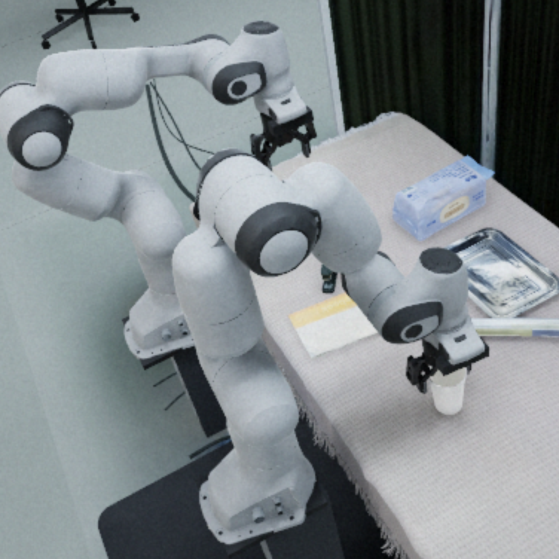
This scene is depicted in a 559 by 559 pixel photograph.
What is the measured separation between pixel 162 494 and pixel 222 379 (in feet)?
3.538

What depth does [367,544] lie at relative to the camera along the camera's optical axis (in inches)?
76.44

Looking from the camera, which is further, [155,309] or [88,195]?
[155,309]

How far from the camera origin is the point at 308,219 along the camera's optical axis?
0.956 meters

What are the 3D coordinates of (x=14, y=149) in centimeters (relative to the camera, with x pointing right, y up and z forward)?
(-45.2, 22.1, 125.0)

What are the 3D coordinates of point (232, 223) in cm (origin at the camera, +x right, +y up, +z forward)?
(-6.0, 7.1, 95.8)

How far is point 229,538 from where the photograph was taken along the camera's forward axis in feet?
4.560

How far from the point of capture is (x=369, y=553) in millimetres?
1925

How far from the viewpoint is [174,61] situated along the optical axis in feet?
4.811

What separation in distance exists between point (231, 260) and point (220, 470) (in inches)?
21.43

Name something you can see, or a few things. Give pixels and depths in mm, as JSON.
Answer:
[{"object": "silver metal tray", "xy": [513, 286], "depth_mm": 1709}, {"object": "light purple tissue pack", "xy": [412, 213], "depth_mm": 1825}]

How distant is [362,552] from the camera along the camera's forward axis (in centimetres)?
193.1

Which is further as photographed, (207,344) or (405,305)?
(405,305)

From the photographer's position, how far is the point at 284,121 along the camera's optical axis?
148.1cm

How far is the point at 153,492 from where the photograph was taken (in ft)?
7.021

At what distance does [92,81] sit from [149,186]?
31.1 cm

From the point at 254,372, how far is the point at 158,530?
1084 mm

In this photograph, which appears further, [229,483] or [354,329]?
[354,329]
